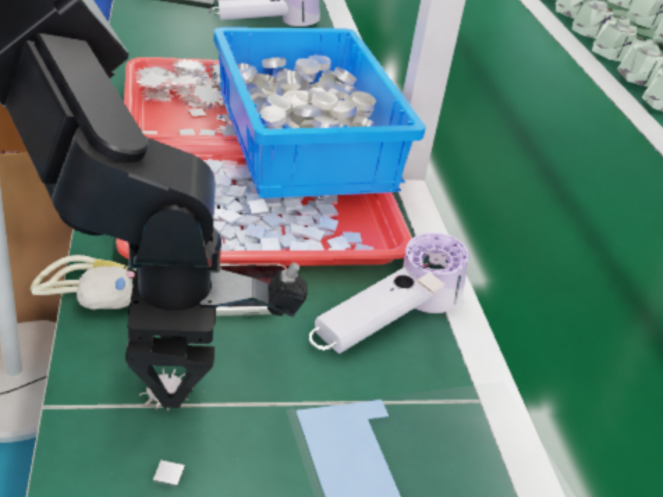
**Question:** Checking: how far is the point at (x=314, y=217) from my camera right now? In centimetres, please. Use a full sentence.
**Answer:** The distance between the lens and the point at (x=314, y=217) is 96.3 cm.

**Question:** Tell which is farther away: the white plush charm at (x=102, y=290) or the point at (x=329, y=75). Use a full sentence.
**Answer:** Between the white plush charm at (x=102, y=290) and the point at (x=329, y=75), the one lying at greater depth is the point at (x=329, y=75).

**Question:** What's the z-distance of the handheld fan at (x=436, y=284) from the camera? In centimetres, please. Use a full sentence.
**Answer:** The distance between the lens and the handheld fan at (x=436, y=284) is 80.0 cm.

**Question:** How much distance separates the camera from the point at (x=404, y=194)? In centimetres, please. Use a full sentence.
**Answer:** The point at (x=404, y=194) appears at a camera distance of 105.1 cm.

